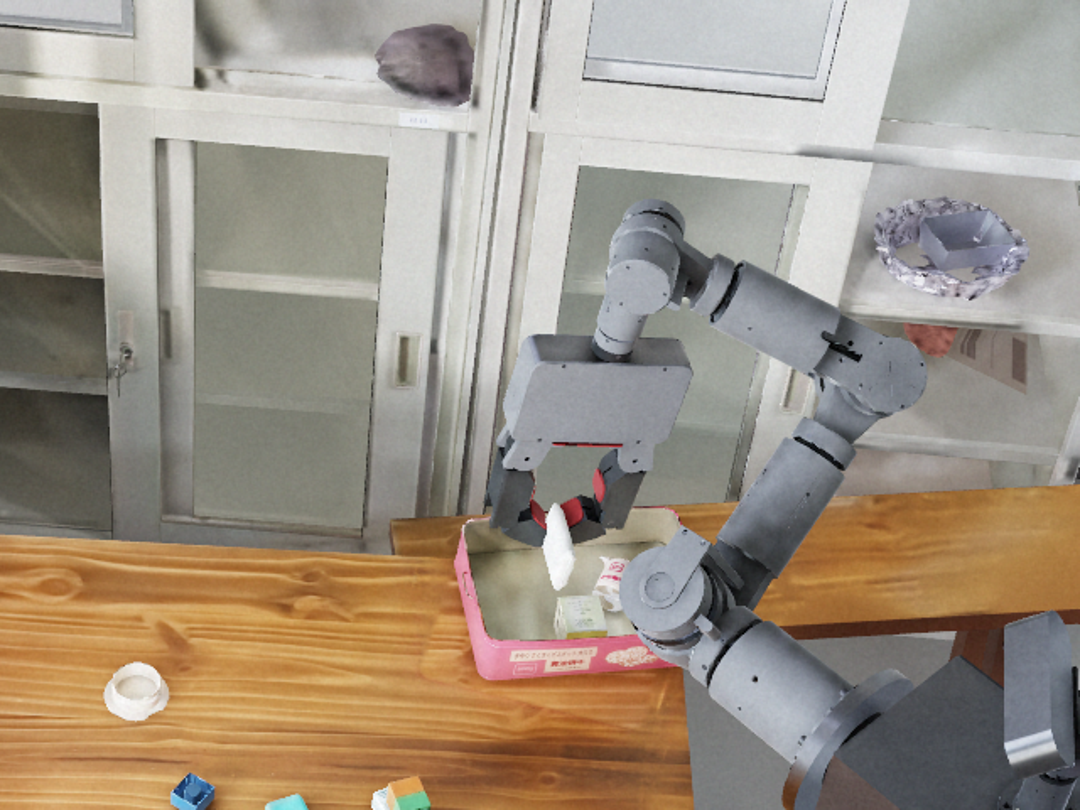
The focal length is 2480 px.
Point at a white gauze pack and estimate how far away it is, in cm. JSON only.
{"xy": [561, 554], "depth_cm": 265.9}
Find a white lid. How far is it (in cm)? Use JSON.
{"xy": [129, 701], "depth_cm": 257.2}
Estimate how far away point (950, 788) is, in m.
2.170
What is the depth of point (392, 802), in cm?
247.8
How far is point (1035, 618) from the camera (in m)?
2.082
